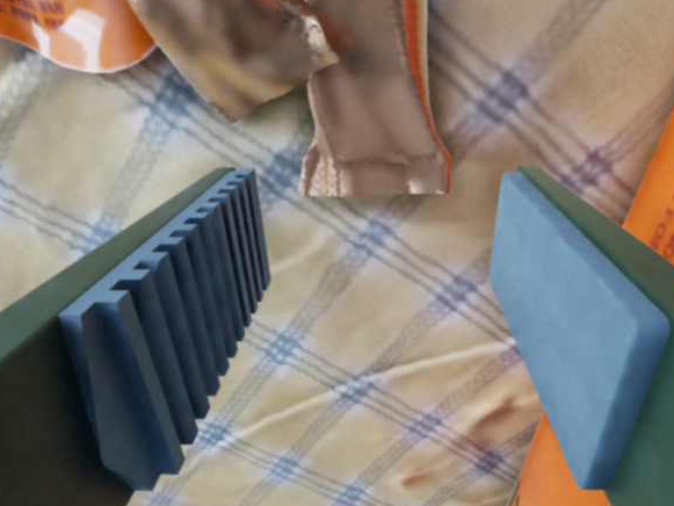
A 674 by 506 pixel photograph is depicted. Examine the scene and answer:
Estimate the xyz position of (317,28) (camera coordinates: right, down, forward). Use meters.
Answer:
(-0.003, -0.040, 0.075)

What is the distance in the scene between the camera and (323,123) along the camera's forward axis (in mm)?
90

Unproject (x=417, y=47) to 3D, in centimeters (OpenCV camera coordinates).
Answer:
(1.6, -3.9, 7.7)

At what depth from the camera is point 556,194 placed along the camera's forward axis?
5.8cm

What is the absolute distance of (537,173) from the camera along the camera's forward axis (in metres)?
0.068

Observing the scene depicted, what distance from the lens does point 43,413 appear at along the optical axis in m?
0.037

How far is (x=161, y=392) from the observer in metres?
0.047

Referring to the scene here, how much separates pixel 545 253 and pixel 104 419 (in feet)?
0.172

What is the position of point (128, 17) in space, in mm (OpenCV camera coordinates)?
(-42, -49, 92)

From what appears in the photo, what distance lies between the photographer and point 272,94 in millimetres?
91

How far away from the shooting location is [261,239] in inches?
3.25

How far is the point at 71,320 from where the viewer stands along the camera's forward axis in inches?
1.50

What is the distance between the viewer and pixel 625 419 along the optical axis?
0.037 meters

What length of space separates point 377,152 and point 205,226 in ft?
0.163

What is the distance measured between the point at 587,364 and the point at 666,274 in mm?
12
